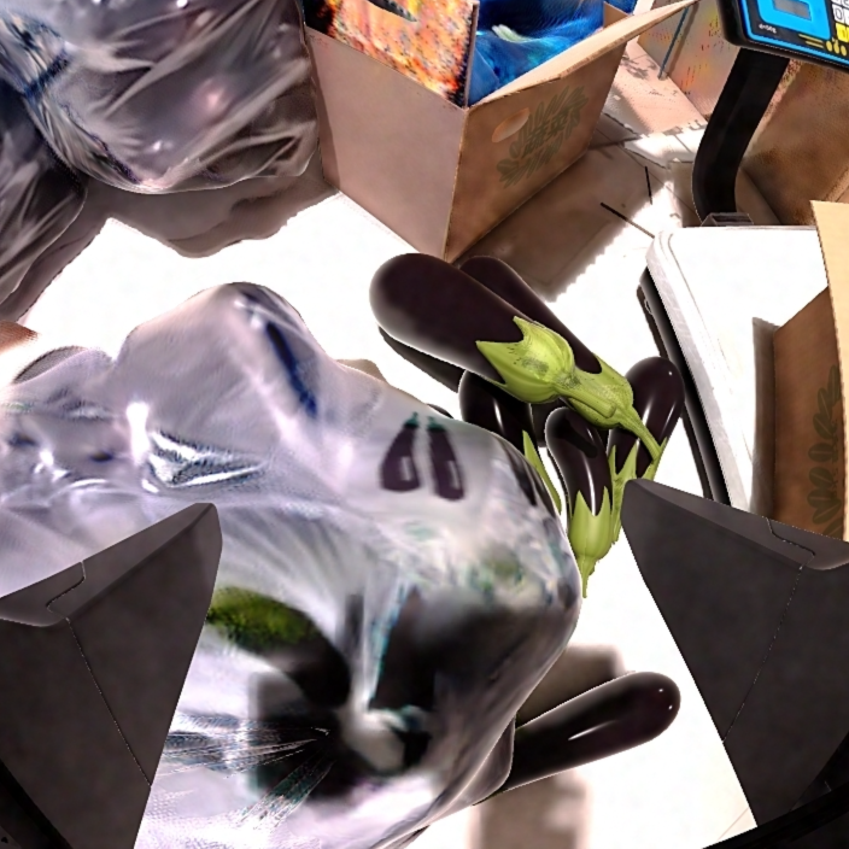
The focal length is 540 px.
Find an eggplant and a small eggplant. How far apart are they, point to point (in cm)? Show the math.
Eggplant: at (414, 316), depth: about 44.2 cm
Small eggplant: at (580, 456), depth: about 42.6 cm
Gap across the image: about 18.1 cm
Depth gap = 44.2 - 42.6 = 1.6 cm
Total distance = sqrt(gap across the image^2 + depth gap^2) = sqrt(18.1^2 + 1.6^2) = 18.2 cm
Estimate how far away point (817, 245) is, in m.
0.46
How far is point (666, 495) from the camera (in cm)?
9.0
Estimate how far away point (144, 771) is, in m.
0.07
